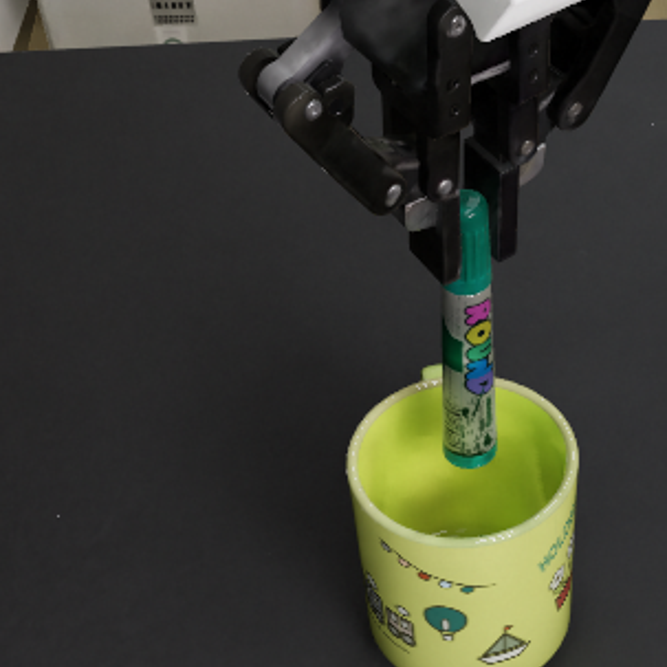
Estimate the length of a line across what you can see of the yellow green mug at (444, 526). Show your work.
Physical span ≈ 8.2 cm
Opposite edges: (354, 522), (574, 533)
Apparent span = √((574 - 354)² + (533 - 522)²) = 220 px
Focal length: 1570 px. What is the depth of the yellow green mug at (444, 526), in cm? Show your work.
Depth = focal length × physical span / apparent span = 1570 × 8.2 / 220 = 58.5 cm
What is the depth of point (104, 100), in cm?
92.8
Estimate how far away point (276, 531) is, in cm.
69.4
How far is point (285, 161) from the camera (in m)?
0.870
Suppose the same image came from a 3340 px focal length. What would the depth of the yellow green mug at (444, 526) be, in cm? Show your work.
Depth = focal length × physical span / apparent span = 3340 × 8.2 / 220 = 124.5 cm
